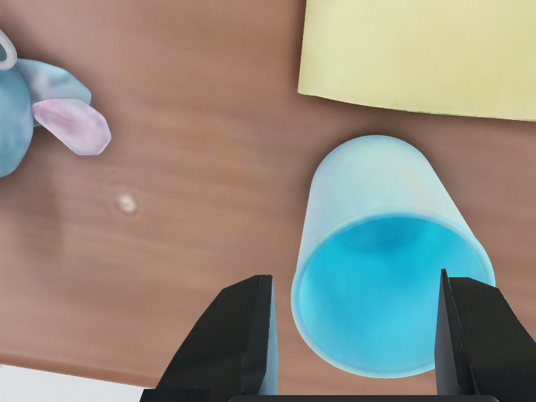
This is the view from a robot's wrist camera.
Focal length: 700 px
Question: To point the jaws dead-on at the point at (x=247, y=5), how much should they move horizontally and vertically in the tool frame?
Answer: left 2.9 centimetres; up 4.4 centimetres

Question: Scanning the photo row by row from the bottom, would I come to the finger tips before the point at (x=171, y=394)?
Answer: no

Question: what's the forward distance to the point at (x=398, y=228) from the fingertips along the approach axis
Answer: 8.3 centimetres

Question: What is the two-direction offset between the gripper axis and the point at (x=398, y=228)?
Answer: right 1.5 centimetres; down 2.5 centimetres

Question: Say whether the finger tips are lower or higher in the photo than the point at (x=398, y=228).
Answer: lower

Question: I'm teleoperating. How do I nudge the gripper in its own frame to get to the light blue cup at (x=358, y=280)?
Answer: right 0.2 centimetres; down 3.2 centimetres; forward 6.3 centimetres

